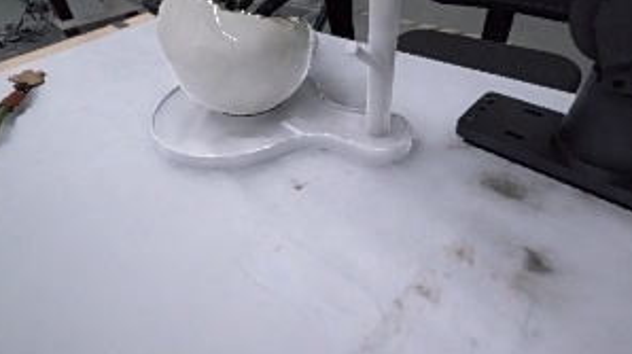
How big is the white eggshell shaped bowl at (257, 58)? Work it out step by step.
True size ≈ 12.5 cm
Opposite edges: (157, 37), (305, 76)
Size in pixels = sqrt((305 - 157)^2 + (76 - 37)^2) = 153 px
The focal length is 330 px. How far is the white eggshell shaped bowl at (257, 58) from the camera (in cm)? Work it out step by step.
Distance from the camera = focal length * true size / size in pixels = 330 * 12.5 / 153 = 27.0 cm
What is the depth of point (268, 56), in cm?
25.4
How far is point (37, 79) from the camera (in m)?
0.420
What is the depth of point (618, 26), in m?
0.166
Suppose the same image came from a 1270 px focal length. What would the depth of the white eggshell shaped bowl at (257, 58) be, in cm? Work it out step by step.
Distance from the camera = focal length * true size / size in pixels = 1270 * 12.5 / 153 = 103.8 cm
